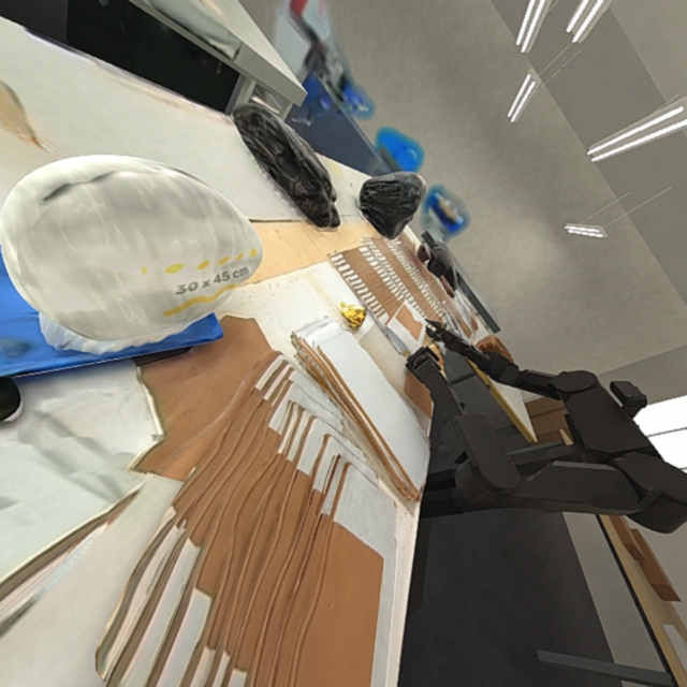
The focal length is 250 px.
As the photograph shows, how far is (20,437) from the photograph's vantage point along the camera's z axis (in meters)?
0.254

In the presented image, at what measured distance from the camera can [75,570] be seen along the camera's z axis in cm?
23.8

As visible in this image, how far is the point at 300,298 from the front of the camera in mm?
692

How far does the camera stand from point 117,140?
0.529 m

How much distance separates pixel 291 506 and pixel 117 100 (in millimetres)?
957

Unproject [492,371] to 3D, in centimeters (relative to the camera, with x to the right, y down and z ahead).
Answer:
(70.9, 13.6, 119.7)

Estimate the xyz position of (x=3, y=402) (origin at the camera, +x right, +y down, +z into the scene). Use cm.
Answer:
(-32.6, 5.6, 24.1)

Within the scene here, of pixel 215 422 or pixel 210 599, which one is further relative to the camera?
pixel 215 422

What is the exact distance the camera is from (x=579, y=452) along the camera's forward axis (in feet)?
2.640

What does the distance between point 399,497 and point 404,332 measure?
59.0 cm

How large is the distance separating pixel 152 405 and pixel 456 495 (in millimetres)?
1061

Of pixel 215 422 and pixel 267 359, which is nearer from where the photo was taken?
pixel 215 422

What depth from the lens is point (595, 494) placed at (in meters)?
0.511

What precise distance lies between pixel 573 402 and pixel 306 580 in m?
0.934

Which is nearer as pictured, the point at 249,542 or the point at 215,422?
the point at 249,542

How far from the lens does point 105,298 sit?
9.81 inches

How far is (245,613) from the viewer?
0.932 ft
